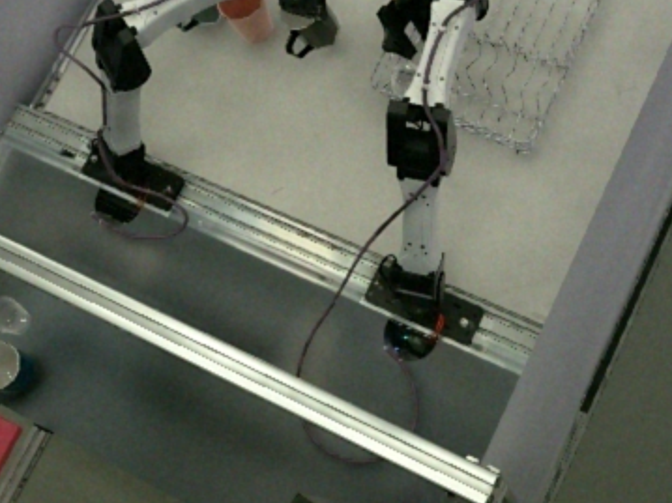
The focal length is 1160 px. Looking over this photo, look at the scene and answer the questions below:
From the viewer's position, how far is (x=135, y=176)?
211.3 cm

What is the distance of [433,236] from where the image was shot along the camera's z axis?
1.80 metres

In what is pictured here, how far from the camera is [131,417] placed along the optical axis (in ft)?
6.68

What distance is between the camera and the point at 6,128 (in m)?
2.26

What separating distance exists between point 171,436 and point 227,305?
0.812 feet

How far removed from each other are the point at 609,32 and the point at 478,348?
0.62 metres

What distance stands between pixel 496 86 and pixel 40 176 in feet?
2.89

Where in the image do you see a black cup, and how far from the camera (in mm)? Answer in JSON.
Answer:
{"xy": [304, 32], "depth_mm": 2024}

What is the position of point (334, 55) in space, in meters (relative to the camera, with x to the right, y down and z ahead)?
(-0.003, -0.370, 2.165)

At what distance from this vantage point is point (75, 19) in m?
2.33

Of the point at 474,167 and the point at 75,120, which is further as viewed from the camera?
the point at 75,120

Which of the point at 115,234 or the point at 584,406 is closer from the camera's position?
the point at 584,406

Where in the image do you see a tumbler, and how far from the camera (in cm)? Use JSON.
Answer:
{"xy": [6, 316], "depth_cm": 212.0}

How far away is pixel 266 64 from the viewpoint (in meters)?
2.19

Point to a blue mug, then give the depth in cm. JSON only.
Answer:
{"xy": [6, 367], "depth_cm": 209.8}

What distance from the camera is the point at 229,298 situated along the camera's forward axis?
6.767 feet

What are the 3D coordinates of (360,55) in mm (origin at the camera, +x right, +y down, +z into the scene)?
(46, -368, 2154)

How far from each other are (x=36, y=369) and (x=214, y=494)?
41.1cm

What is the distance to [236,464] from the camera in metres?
1.98

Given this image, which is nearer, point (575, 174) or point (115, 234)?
point (575, 174)
